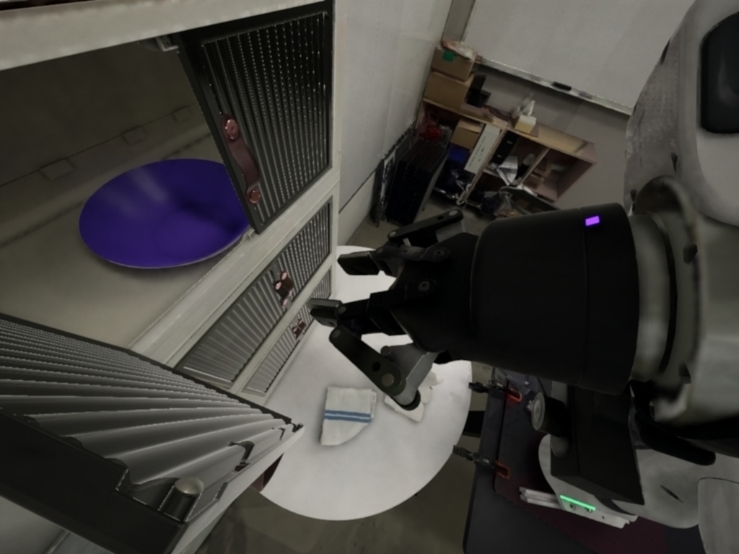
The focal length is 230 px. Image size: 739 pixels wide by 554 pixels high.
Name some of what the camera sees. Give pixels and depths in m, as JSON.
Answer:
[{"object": "white towel", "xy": [335, 428], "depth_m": 0.665}, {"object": "purple dish", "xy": [162, 203], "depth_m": 0.350}, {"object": "cabinet tier", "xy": [269, 285], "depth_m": 0.414}]

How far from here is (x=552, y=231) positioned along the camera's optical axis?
8.2 centimetres

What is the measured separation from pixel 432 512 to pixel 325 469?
978 millimetres

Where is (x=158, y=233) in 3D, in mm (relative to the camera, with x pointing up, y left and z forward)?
(65, 312, 336)

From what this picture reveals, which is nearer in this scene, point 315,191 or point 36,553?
point 315,191

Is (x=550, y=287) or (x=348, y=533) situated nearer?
(x=550, y=287)

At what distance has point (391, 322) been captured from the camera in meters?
0.15

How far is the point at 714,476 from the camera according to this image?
34.9 centimetres

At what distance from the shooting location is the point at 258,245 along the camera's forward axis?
32.5 centimetres

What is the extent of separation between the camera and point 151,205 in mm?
341

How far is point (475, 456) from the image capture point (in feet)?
1.99

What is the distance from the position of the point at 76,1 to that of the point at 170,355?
0.29 m

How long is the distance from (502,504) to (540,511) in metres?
0.10

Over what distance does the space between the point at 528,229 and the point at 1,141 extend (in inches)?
21.31

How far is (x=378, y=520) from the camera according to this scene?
113.8 cm

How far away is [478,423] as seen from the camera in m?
0.84

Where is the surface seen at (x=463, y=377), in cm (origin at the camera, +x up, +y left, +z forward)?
(-36.7, -34.3, 82.8)

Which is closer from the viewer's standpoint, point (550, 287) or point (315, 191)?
point (550, 287)
